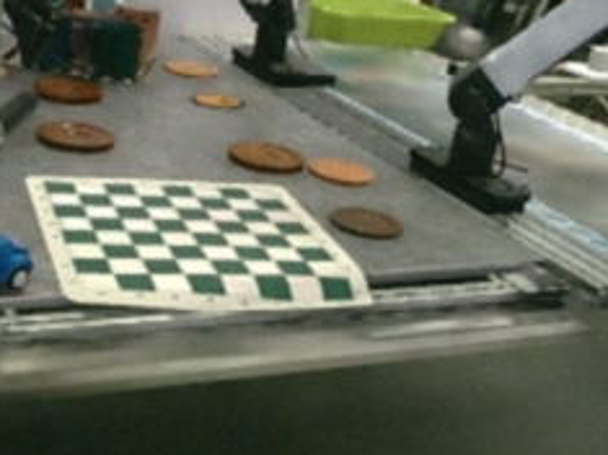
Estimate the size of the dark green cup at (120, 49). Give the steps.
True size ~ 8.6 cm
Opposite edges: (90, 45), (141, 53)
Size in the image = sqrt((141 - 90)**2 + (53 - 45)**2) = 52 px
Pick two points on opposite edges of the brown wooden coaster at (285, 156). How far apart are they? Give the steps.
True size ~ 11.2 cm
Opposite edges: (227, 158), (304, 158)
Size in the image = 304 - 227 = 77 px
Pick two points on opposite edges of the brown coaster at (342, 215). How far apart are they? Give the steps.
True size ~ 9.2 cm
Opposite edges: (328, 215), (403, 230)
Size in the image = sqrt((403 - 328)**2 + (230 - 215)**2) = 76 px
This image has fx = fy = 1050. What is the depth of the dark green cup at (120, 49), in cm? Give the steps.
Distance from the camera = focal length * true size / size in the image = 1050 * 8.6 / 52 = 173.7 cm
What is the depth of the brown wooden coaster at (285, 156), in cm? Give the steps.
Distance from the camera = focal length * true size / size in the image = 1050 * 11.2 / 77 = 152.7 cm
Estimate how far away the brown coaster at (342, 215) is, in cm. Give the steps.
Distance from the camera = focal length * true size / size in the image = 1050 * 9.2 / 76 = 127.1 cm
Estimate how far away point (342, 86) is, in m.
1.960
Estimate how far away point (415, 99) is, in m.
1.940
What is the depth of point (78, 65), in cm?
183.6
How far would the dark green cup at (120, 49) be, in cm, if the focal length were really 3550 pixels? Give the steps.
Distance from the camera = focal length * true size / size in the image = 3550 * 8.6 / 52 = 587.1 cm
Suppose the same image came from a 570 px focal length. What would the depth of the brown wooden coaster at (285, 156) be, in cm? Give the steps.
Distance from the camera = focal length * true size / size in the image = 570 * 11.2 / 77 = 82.9 cm
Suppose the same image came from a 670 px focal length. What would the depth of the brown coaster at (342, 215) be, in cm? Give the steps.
Distance from the camera = focal length * true size / size in the image = 670 * 9.2 / 76 = 81.1 cm
